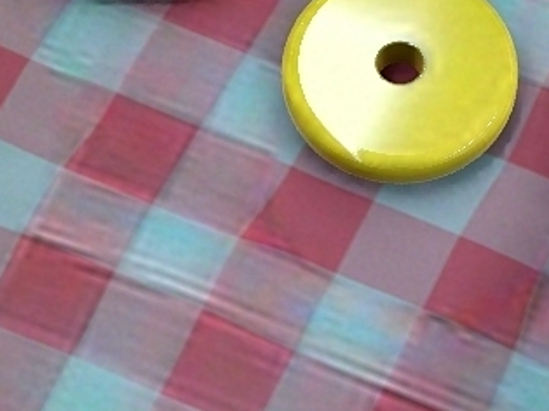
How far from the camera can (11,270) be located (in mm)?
687

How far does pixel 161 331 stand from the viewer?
26.58 inches

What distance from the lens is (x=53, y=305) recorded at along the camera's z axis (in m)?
0.682

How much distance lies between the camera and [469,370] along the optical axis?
666 millimetres

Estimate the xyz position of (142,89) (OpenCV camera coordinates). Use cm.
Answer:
(-4.3, -3.8, 71.2)

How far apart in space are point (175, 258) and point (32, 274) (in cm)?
4.5

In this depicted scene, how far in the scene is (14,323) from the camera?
2.232 feet

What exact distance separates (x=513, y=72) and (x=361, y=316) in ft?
0.308

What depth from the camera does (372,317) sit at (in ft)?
2.214

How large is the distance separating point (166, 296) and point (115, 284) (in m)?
0.017

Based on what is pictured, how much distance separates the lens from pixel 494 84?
69.2 centimetres

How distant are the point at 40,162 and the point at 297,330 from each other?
4.02 inches

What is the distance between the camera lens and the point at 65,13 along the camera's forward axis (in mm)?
725

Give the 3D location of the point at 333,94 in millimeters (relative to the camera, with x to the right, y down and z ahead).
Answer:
(19, -35, 692)
